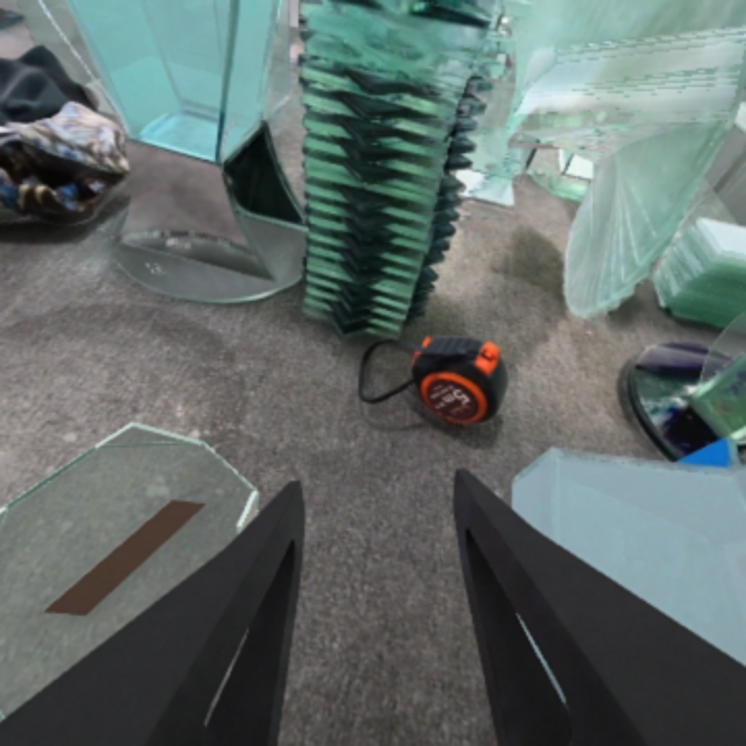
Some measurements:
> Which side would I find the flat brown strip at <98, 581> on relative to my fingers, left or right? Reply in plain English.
Going by the photo, left.
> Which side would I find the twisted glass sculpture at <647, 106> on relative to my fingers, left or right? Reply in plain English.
Going by the photo, right.
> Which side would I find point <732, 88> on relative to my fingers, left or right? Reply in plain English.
Going by the photo, right.
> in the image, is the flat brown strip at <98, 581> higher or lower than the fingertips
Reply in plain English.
The flat brown strip at <98, 581> is lower in the image.
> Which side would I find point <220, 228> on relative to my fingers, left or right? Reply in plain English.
Going by the photo, left.
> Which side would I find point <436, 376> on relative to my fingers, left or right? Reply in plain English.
Going by the photo, right.
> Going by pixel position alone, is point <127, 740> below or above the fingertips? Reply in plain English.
In the camera image, point <127, 740> is below the fingertips.
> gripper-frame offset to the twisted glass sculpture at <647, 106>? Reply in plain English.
Move the gripper 17.2 centimetres to the right, 10.9 centimetres up and 21.4 centimetres forward.
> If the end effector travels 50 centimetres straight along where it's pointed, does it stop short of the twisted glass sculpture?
nope
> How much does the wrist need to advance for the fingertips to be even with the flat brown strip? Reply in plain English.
The flat brown strip is 5.9 centimetres ahead.
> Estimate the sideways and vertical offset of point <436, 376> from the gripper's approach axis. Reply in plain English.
To center point <436, 376> on the tool axis, the gripper moves 4.5 centimetres to the right and 5.7 centimetres down.
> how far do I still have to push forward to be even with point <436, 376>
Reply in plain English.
That'd be 17.2 centimetres.
